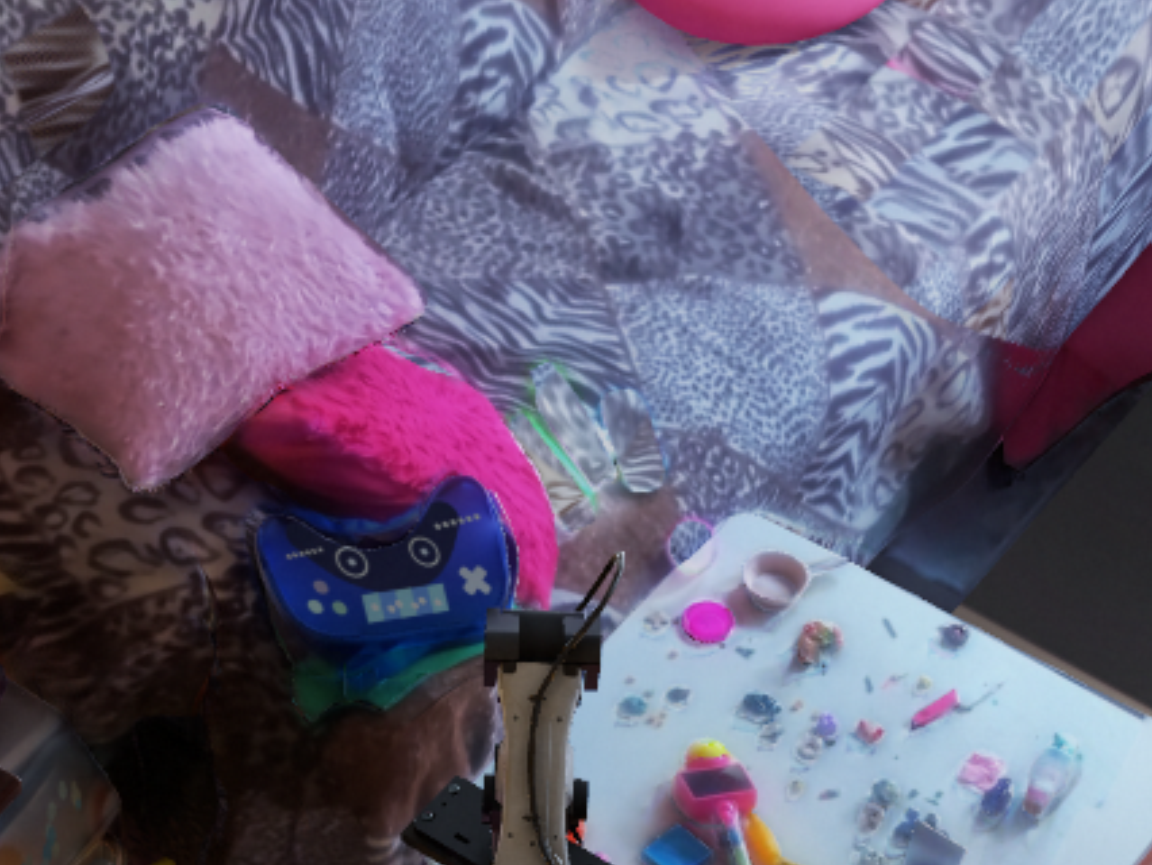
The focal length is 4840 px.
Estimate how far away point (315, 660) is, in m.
4.471
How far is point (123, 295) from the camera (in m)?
4.572
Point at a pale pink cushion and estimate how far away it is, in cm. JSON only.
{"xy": [174, 233], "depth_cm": 460.8}
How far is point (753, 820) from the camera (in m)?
4.574
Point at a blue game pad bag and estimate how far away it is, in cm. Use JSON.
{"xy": [442, 612], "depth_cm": 446.3}
